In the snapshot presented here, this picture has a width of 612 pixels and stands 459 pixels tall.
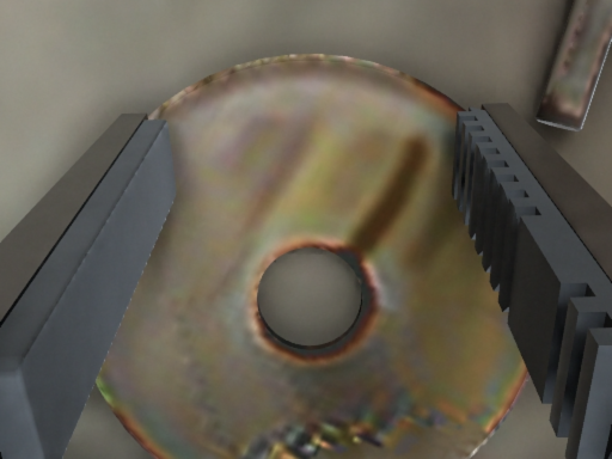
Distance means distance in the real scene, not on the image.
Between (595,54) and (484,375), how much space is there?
4.8 centimetres

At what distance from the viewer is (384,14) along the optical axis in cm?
9.9

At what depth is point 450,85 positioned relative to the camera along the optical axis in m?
0.100

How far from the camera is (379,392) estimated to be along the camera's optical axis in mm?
105

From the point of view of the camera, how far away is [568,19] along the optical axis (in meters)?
0.095

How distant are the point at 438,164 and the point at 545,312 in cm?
4.5

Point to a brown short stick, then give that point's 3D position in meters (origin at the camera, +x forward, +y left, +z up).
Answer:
(582,78), at (0.093, -0.037, 0.020)

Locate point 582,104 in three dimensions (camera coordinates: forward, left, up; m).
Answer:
(0.094, -0.037, 0.017)

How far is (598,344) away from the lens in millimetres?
47

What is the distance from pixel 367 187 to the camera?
0.100 metres

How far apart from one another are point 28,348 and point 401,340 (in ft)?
0.212

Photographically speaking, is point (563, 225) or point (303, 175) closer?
point (563, 225)

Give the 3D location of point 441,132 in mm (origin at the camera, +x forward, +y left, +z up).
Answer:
(99, -19, 14)

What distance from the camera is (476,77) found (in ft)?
0.328

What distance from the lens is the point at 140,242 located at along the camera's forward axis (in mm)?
80

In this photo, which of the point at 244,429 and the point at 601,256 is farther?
the point at 244,429

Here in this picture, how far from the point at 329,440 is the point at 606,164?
5.8cm
